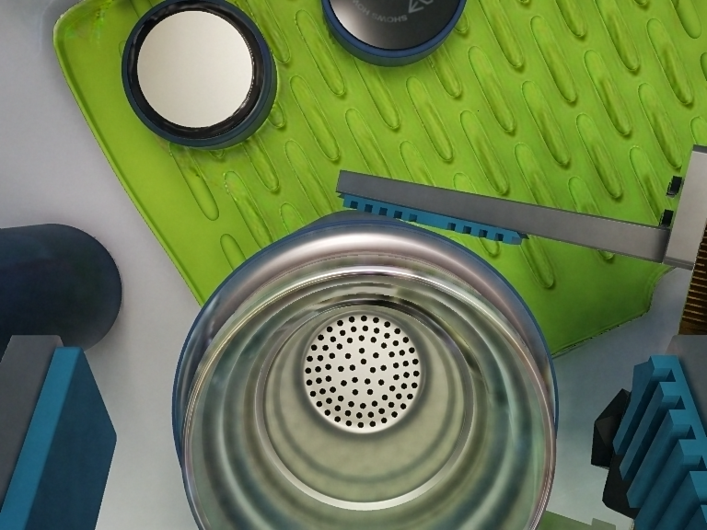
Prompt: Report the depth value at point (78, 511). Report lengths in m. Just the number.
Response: 0.097

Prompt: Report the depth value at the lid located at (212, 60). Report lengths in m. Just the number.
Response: 0.327

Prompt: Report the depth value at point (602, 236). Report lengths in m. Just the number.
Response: 0.180

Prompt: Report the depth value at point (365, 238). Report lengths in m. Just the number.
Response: 0.125

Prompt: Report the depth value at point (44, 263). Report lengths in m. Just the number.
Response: 0.294

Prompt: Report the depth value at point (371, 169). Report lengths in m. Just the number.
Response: 0.364

